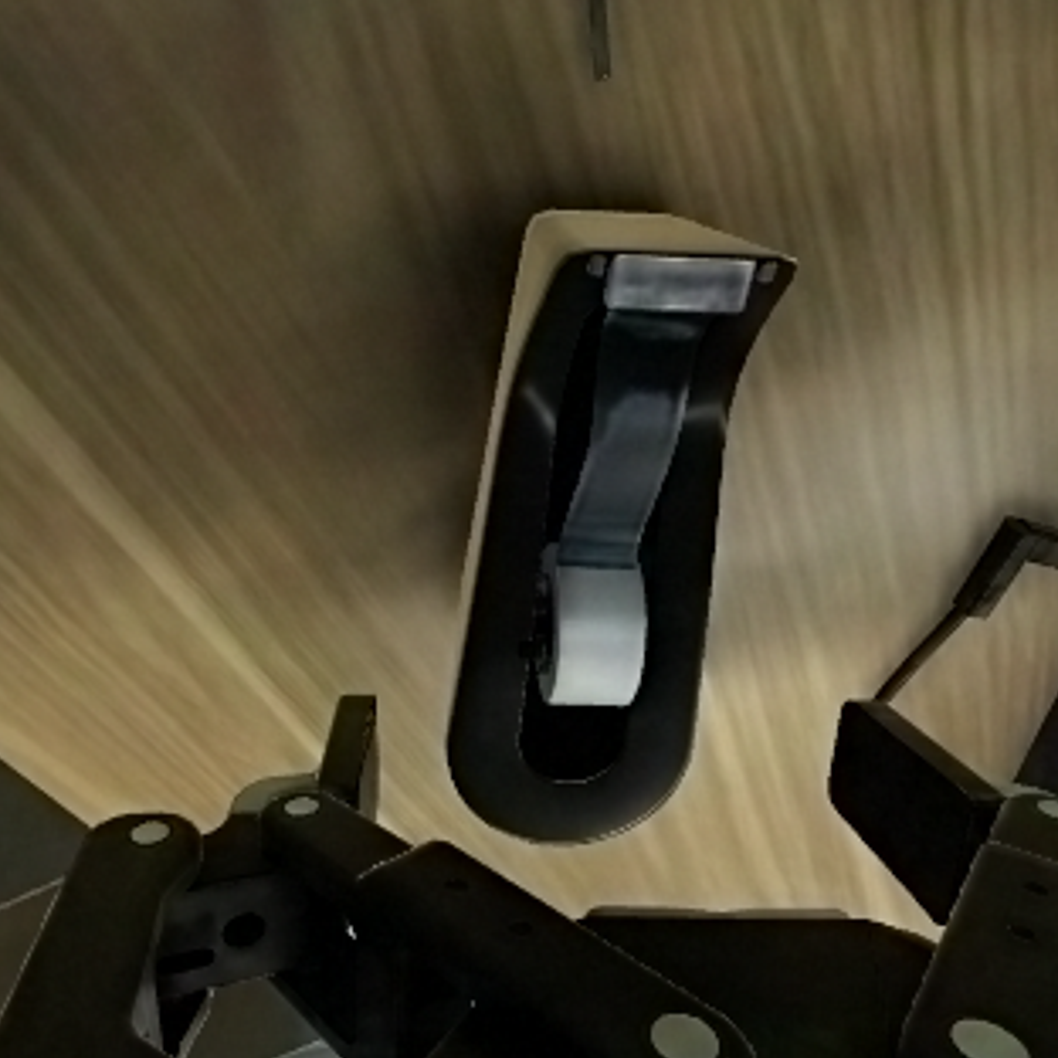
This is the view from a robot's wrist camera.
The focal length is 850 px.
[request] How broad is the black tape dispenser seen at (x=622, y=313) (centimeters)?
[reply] ~5.6 centimeters
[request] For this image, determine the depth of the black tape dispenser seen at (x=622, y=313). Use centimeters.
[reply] ~14.4 centimeters
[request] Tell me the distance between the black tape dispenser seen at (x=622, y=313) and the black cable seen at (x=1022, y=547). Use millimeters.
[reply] ~170 millimeters
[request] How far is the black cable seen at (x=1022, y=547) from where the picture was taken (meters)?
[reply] ~0.241 meters
